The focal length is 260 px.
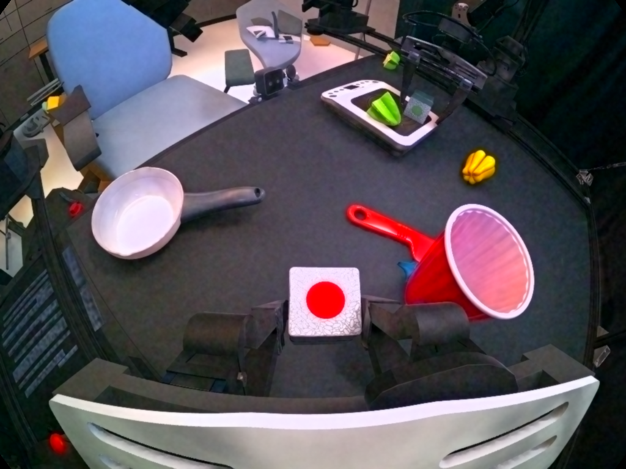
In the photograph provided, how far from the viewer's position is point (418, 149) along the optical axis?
15.73 inches

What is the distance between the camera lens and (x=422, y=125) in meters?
0.38

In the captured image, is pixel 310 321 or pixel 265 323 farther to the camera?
pixel 310 321

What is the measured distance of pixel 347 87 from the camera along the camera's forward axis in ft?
1.40

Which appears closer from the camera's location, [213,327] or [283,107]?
[213,327]

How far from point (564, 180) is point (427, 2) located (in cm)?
65.9

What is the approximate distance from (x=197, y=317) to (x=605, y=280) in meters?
0.68

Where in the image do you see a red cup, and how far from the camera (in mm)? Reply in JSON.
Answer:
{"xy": [476, 245], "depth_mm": 229}

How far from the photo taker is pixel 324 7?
0.44m

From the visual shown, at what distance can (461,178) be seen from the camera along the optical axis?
381mm

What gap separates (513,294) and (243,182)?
0.32 m

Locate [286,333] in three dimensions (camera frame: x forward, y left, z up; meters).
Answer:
(0.234, 0.025, -0.092)

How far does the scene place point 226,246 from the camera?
270mm

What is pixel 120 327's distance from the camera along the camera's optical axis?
8.18 inches

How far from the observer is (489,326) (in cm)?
25.8

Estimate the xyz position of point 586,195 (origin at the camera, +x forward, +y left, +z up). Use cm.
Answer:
(45.7, -78.6, 11.3)

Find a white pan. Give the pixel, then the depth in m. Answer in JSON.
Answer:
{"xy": [150, 201], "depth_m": 0.281}

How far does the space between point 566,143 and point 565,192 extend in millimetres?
223

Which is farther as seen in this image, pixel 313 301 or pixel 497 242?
pixel 497 242
